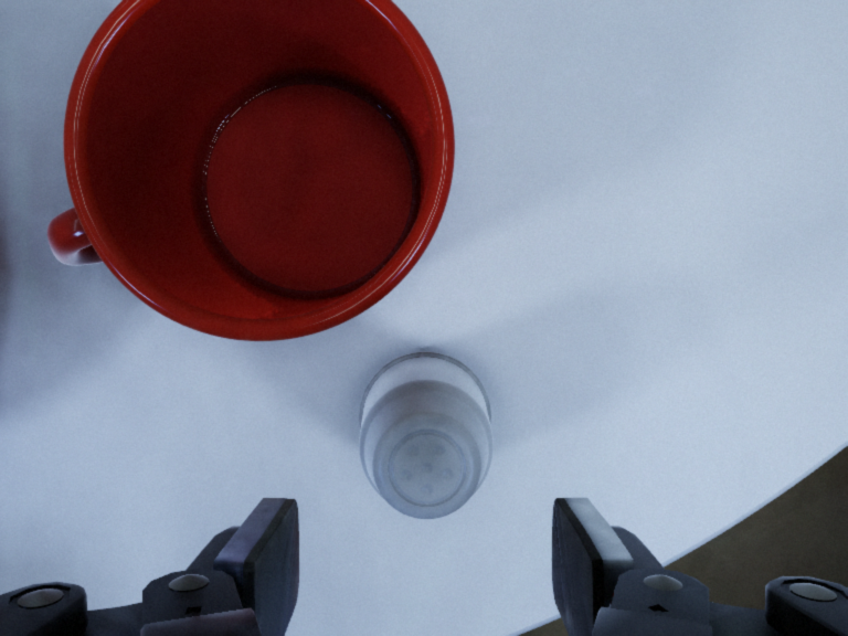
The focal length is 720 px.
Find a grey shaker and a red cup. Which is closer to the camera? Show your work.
Grey shaker: at (428, 393), depth ≈ 19.6 cm
Red cup: at (268, 235), depth ≈ 24.8 cm
Compare the depths: 19.6 < 24.8
Closer: grey shaker
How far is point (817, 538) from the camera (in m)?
1.00
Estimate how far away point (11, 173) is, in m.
0.25
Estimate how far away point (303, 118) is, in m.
0.25
